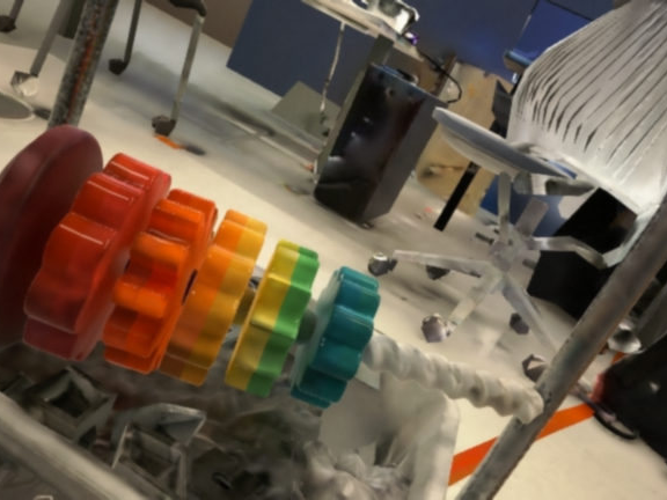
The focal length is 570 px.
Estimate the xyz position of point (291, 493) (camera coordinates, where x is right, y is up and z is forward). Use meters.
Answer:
(-0.027, -0.154, 0.359)

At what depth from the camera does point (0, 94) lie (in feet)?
4.90

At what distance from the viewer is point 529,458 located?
1.06 meters

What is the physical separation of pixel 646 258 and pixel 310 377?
256 mm

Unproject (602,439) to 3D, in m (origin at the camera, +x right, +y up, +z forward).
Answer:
(0.621, -0.436, 1.297)

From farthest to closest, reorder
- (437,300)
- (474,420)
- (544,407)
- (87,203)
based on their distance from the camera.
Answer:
(437,300), (474,420), (544,407), (87,203)

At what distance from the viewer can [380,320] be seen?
1.32 metres

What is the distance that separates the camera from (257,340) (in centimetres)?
36.7

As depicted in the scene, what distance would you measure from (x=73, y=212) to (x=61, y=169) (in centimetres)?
3.5

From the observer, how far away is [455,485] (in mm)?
880

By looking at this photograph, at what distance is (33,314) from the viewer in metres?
0.33

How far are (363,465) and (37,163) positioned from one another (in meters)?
0.30

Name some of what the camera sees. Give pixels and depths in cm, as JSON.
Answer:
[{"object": "grey hollow block", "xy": [52, 401], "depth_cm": 31.4}, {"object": "stacking gear", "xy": [354, 299], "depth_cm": 38.2}]

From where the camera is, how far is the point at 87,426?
0.30 m

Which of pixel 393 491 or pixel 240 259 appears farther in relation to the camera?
pixel 393 491

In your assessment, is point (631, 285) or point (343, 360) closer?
point (343, 360)

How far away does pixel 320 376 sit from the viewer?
37.8cm

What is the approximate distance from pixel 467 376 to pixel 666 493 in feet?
3.52
